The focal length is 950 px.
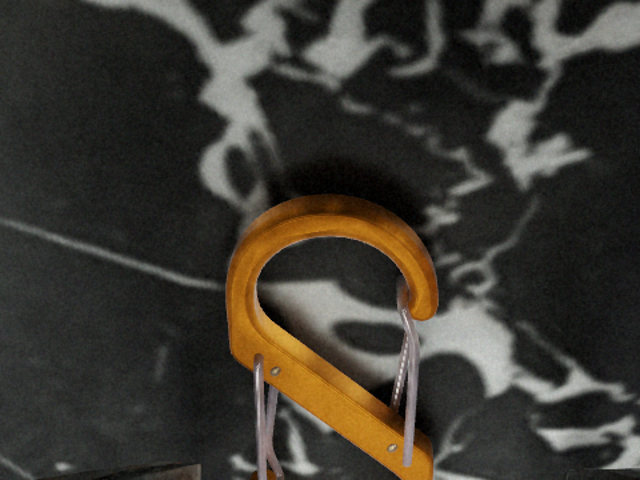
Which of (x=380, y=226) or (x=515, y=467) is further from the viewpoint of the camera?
(x=515, y=467)

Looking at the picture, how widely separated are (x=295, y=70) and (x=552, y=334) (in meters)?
0.043

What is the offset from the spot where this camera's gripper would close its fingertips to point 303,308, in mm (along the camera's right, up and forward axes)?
(-10, 14, 2)

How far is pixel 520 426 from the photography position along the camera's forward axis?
115 millimetres

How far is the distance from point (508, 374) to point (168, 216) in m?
0.043

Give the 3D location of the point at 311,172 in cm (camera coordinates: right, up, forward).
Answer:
(-0.1, 0.7, 9.9)

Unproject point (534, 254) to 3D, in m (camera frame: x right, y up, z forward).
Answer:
(0.023, -0.002, 0.103)

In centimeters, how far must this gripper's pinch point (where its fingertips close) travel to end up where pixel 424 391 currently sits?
0.9

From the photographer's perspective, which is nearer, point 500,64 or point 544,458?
point 500,64

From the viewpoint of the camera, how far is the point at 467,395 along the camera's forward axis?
0.113 m

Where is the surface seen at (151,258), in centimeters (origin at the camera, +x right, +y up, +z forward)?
(-1.8, -0.2, 10.6)

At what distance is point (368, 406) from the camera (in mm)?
109

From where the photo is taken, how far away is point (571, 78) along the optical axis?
93 mm

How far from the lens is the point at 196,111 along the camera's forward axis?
0.316ft

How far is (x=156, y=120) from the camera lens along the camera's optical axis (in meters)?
0.097

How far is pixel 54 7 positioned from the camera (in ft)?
0.301

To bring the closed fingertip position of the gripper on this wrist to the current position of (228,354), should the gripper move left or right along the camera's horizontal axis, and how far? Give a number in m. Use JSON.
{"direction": "left", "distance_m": 0.019}

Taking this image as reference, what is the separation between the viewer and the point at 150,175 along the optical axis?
0.100 m

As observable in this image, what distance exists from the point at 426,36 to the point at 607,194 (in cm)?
2.6

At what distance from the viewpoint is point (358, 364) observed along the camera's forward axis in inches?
4.40

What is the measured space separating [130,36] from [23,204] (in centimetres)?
2.3
